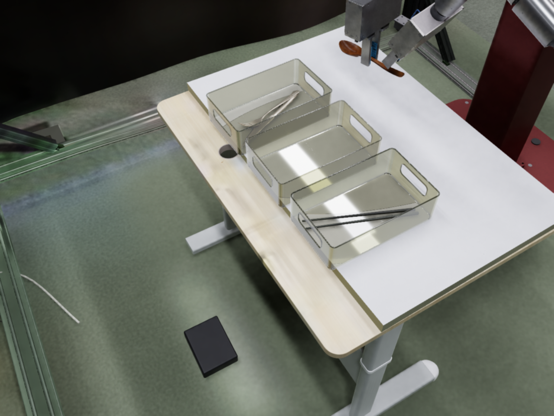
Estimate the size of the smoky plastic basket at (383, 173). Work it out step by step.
Real size ≈ 27.5 cm
Edges: (303, 236), (421, 174)
Size in pixels = √((421 − 303)² + (236 − 174)²) = 133 px
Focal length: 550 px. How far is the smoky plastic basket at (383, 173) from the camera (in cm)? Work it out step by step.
Depth = focal length × real size ÷ size in pixels = 550 × 27.5 ÷ 133 = 113.7 cm
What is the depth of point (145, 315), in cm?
169.8
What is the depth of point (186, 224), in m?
1.92
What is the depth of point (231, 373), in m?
1.59
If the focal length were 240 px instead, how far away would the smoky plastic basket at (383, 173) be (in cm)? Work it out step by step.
Depth = focal length × real size ÷ size in pixels = 240 × 27.5 ÷ 133 = 49.6 cm
